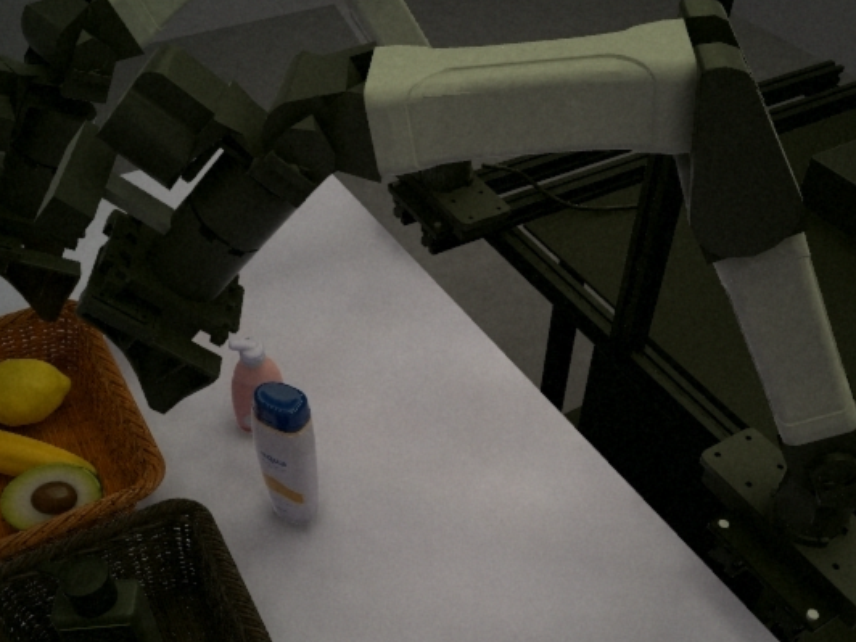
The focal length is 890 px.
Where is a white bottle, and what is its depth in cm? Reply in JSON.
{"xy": [277, 448], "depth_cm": 75.0}
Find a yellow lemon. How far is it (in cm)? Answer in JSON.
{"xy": [15, 403], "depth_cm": 86.4}
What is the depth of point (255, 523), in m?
0.836
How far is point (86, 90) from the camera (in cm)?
71.6
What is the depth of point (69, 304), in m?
0.936
